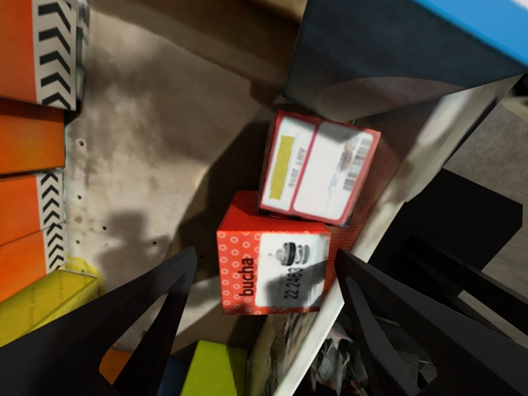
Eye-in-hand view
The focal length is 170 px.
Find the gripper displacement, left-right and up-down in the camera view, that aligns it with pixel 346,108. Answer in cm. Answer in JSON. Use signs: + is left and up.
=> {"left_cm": -5.5, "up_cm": 8.1}
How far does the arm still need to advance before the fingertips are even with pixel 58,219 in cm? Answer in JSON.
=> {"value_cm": 7.6}
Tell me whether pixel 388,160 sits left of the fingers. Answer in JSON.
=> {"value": false}
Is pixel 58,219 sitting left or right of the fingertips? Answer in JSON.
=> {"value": "left"}
